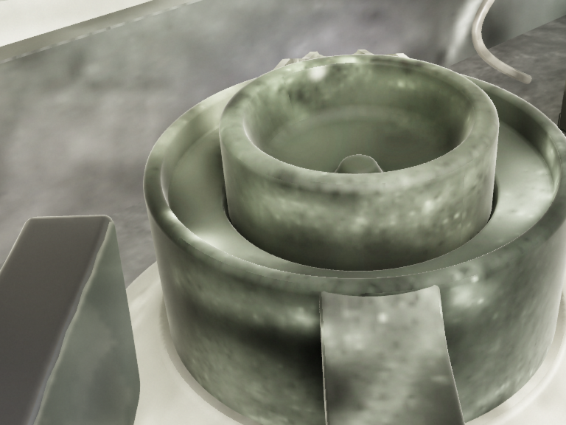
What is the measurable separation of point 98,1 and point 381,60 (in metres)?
0.27

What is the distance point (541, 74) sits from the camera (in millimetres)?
596

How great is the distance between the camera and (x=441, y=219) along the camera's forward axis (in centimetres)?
17.4

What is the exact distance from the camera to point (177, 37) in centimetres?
46.1

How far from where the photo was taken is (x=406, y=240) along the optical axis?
0.570ft

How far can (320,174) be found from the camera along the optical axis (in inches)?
6.69

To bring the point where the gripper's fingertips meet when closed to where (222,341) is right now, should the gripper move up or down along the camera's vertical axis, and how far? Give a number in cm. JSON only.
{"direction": "down", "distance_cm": 1.9}

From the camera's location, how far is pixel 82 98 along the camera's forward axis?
0.44 meters

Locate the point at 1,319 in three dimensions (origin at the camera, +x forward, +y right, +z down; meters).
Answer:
(0.061, -0.020, 0.007)

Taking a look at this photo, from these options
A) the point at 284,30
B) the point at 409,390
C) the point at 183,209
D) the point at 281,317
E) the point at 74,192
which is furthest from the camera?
the point at 284,30

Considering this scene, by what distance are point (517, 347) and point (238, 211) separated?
2.61 inches

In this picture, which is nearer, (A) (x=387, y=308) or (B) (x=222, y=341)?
(A) (x=387, y=308)

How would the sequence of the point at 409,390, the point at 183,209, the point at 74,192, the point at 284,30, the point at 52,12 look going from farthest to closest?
the point at 284,30 → the point at 74,192 → the point at 52,12 → the point at 183,209 → the point at 409,390

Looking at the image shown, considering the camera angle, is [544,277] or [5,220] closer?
[544,277]

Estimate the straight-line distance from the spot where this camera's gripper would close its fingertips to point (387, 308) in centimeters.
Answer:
7.7

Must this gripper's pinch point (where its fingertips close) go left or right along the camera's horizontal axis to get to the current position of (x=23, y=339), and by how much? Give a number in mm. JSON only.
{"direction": "left", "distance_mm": 25}

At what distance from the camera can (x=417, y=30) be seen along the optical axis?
0.58 meters

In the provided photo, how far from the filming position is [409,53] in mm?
582

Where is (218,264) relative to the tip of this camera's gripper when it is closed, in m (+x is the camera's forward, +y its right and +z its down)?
(0.086, -0.020, 0.003)

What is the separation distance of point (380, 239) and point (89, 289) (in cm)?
11.2

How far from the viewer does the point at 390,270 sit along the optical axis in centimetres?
17.5

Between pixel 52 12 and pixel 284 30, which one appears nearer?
pixel 52 12

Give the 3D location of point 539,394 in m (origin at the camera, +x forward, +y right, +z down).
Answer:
(0.190, 0.057, 0.041)

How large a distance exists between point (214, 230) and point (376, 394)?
2.38 inches

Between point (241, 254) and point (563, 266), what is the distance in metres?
0.07

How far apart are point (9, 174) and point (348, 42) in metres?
0.23

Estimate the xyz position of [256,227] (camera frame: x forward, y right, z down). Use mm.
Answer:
(184, -6, 3)
